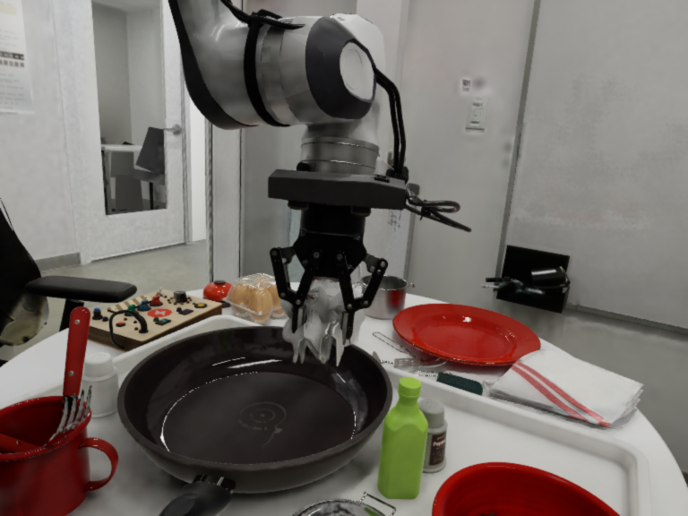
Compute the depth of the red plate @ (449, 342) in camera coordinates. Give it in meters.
The range from the camera to the red plate @ (449, 342) is 0.842 meters.
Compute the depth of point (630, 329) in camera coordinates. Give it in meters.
The range from the camera to point (630, 329) is 1.532 meters.
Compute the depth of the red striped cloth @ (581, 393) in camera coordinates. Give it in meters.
The range from the camera to the red striped cloth @ (581, 393) is 0.643 meters.
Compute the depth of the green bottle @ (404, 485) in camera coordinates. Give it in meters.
The range from the camera to the green bottle @ (404, 485) is 0.467 meters.
